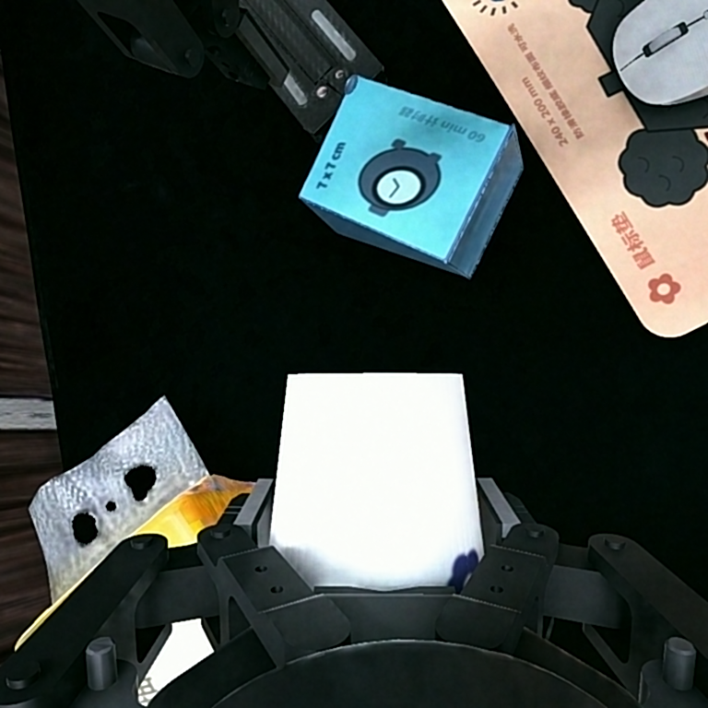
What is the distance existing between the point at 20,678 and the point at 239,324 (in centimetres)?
29.9

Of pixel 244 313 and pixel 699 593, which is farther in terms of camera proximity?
pixel 244 313

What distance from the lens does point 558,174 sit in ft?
1.099

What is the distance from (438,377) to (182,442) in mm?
231

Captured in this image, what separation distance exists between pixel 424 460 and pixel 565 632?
0.724 feet

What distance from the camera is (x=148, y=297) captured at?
0.411 m

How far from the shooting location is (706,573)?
0.963 ft

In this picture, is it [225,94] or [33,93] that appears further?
[33,93]

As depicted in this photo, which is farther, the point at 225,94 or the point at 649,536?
the point at 225,94

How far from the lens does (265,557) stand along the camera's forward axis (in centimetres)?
13.1

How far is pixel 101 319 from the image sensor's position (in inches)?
16.58

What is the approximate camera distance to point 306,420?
15.4 cm

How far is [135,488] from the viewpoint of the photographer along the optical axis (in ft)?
1.303

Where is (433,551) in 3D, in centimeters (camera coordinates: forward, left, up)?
(14.5, -1.9, -4.8)

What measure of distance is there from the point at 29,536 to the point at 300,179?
0.669m

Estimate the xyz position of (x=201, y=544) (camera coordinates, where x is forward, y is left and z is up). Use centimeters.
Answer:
(14.7, 3.8, -4.7)

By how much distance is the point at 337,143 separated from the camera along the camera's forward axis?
31.1 centimetres

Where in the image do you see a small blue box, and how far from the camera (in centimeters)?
(399, 159), 29.9 centimeters
